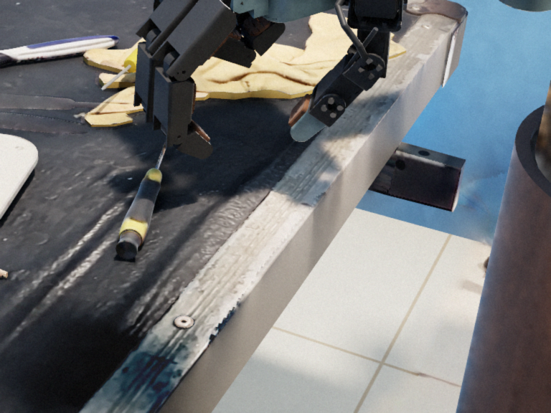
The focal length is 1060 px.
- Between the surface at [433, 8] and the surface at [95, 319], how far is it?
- 21.5 inches
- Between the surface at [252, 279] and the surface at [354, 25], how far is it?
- 6.3 inches
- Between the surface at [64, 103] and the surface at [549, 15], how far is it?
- 44.7 inches
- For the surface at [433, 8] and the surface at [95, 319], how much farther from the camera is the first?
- 16.4 inches
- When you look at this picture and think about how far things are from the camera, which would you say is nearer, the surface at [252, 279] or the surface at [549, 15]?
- the surface at [252, 279]
